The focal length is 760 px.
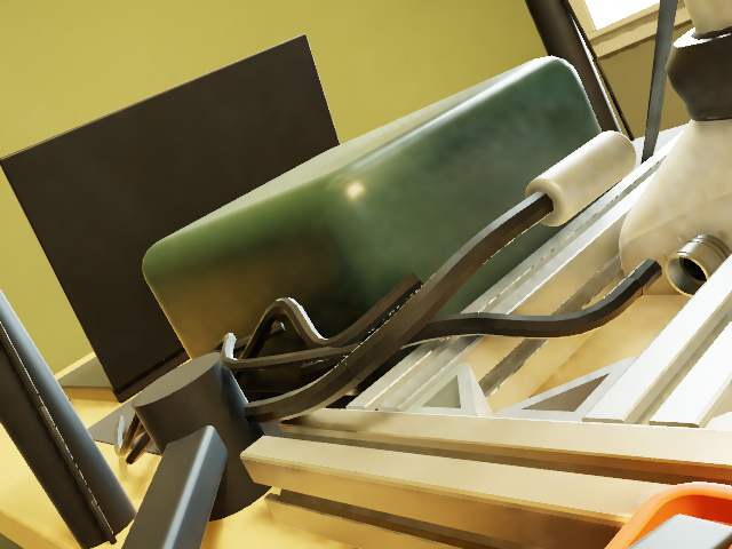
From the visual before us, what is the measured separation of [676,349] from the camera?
0.779ft

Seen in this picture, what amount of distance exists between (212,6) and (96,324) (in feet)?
3.331

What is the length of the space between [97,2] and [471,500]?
138.2cm

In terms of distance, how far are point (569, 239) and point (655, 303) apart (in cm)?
5.7

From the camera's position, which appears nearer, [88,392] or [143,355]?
[143,355]

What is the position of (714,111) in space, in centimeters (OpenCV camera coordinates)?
(14.4, -6.7, 31.5)

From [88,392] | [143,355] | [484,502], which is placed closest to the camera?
[484,502]

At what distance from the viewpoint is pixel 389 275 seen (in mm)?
354

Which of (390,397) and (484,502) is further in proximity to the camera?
(390,397)

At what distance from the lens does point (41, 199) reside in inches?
25.17

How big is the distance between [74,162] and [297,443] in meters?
0.439

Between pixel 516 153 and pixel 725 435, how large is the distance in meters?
0.246

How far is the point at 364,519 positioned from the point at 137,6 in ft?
4.439

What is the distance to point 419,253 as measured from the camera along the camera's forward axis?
1.187 feet

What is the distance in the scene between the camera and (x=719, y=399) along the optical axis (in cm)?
20.4

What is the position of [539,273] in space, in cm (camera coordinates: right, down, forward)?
(8.4, 0.0, 36.9)

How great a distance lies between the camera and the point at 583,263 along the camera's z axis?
37.2cm

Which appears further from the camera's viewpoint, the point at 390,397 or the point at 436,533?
the point at 390,397

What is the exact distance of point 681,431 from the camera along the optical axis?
19.7cm

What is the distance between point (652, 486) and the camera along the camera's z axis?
18.2 centimetres

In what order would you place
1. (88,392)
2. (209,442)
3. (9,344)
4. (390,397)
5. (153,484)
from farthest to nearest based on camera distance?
1. (88,392)
2. (9,344)
3. (209,442)
4. (153,484)
5. (390,397)

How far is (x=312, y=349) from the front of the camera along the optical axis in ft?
1.113

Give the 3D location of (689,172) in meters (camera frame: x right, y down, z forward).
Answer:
(0.142, -0.045, 0.337)
